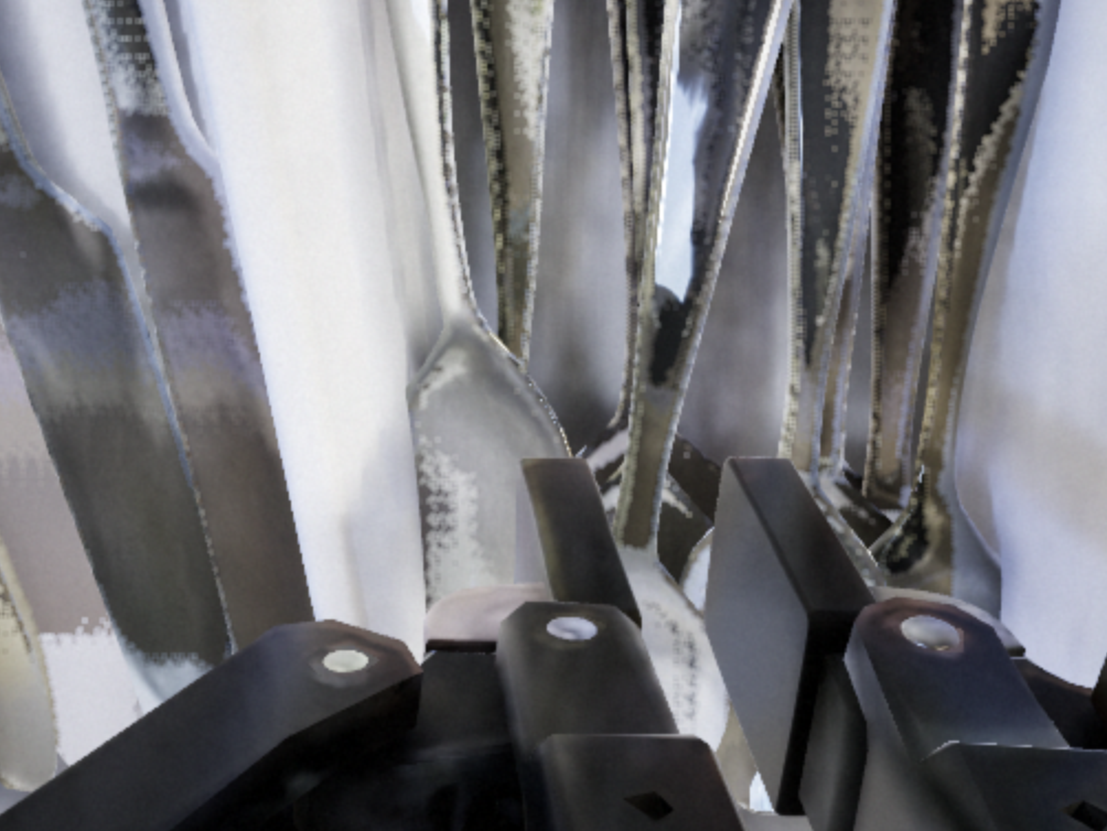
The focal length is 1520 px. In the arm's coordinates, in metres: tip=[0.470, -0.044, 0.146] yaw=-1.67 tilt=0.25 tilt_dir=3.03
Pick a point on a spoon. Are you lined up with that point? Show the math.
Spoon: at (834, 89)
Spot straight below the gripper: (606, 309)
Gap right in the picture: about 0.018 m
Gap up in the picture: about 0.039 m
Picture right, in the arm's axes = (cos(yaw), sin(yaw)) = (cos(-1.67), sin(-1.67)) = (-0.099, -0.995)
Picture up, in the arm's axes = (-sin(yaw), cos(yaw)) = (0.995, -0.099)
Move = gap right * picture right + gap up * picture up = 0.018 * (-0.099, -0.995) + 0.039 * (0.995, -0.099) = (0.037, -0.022) m
Target = tip + move = (0.470, -0.044) + (0.037, -0.022) = (0.507, -0.066) m
Distance to move = sqrt(0.037^2 + (-0.022)^2) = 0.043 m
Lined up (within 0.02 m)? 0.043 >= 0.02, so no
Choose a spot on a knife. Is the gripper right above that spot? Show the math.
Knife: at (67, 252)
Spot straight below the gripper: (606, 309)
Gap right in the picture: about -0.071 m
Gap up in the picture: about 0.008 m
Picture right, in the arm's axes = (cos(yaw), sin(yaw)) = (cos(-1.67), sin(-1.67)) = (-0.099, -0.995)
Picture up, in the arm's axes = (-sin(yaw), cos(yaw)) = (0.995, -0.099)
Move = gap right * picture right + gap up * picture up = -0.071 * (-0.099, -0.995) + 0.008 * (0.995, -0.099) = (0.015, 0.070) m
Target = tip + move = (0.470, -0.044) + (0.015, 0.070) = (0.485, 0.026) m
Distance to move = sqrt(0.015^2 + 0.070^2) = 0.072 m
Lined up (within 0.02 m)? 0.072 >= 0.02, so no
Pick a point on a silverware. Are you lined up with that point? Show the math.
Silverware: at (1, 457)
Spot straight below the gripper: (606, 309)
Gap right in the picture: about -0.085 m
Gap up in the picture: about -0.028 m
Picture right, in the arm's axes = (cos(yaw), sin(yaw)) = (cos(-1.67), sin(-1.67)) = (-0.099, -0.995)
Picture up, in the arm's axes = (-sin(yaw), cos(yaw)) = (0.995, -0.099)
Move = gap right * picture right + gap up * picture up = -0.085 * (-0.099, -0.995) + (-0.028) * (0.995, -0.099) = (-0.019, 0.087) m
Target = tip + move = (0.470, -0.044) + (-0.019, 0.087) = (0.451, 0.043) m
Distance to move = sqrt((-0.019)^2 + 0.087^2) = 0.089 m
Lined up (within 0.02 m)? 0.089 >= 0.02, so no
